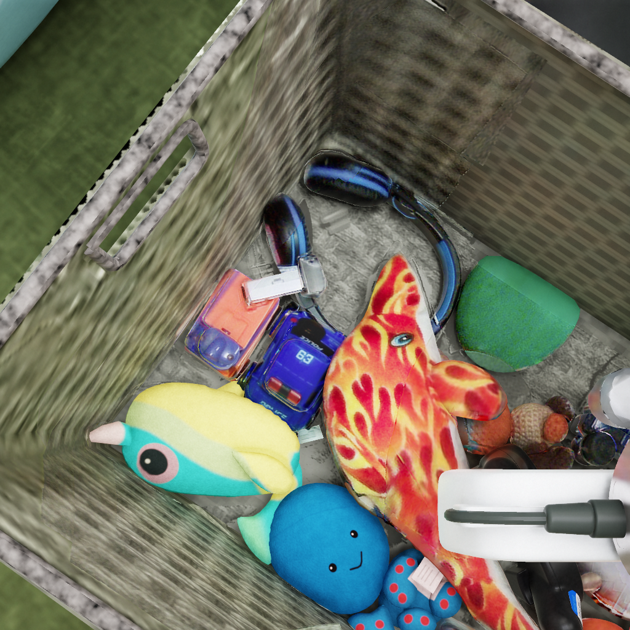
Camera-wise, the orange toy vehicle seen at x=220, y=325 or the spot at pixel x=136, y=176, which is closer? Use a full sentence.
Of the orange toy vehicle seen at x=220, y=325 and the spot at pixel x=136, y=176, the camera is closer to the spot at pixel x=136, y=176.

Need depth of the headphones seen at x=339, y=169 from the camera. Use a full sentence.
The range from the camera to the headphones seen at x=339, y=169 is 82.1 centimeters.

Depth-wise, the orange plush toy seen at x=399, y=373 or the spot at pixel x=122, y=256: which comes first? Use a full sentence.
Looking at the orange plush toy seen at x=399, y=373 and the spot at pixel x=122, y=256, the camera sits closer to the spot at pixel x=122, y=256.

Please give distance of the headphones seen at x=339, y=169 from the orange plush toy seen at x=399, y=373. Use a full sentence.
The actual distance between the headphones seen at x=339, y=169 and the orange plush toy seen at x=399, y=373 is close to 17.8 centimeters.

